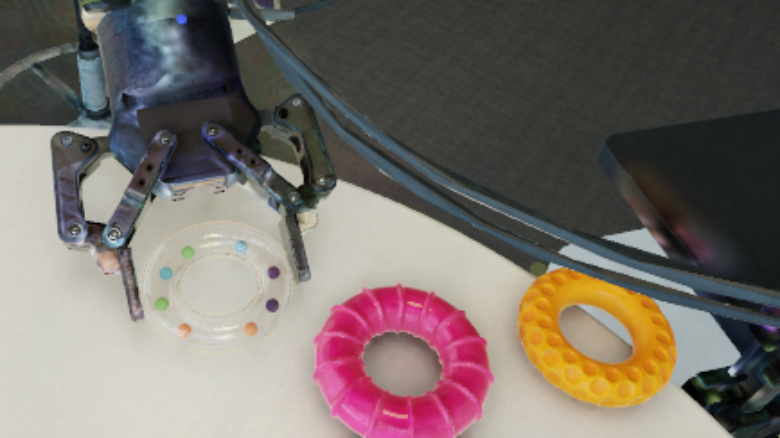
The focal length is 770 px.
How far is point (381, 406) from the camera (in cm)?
37.4
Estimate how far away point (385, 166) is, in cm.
26.8
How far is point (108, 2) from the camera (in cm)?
35.2
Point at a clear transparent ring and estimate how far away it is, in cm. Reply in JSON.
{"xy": [166, 300], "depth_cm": 39.5}
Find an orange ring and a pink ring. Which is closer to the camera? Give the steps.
Orange ring: at (568, 284), depth ≈ 44.7 cm
Pink ring: at (459, 385), depth ≈ 38.6 cm
Comparison: 38.6 < 44.7
Closer to the camera: pink ring
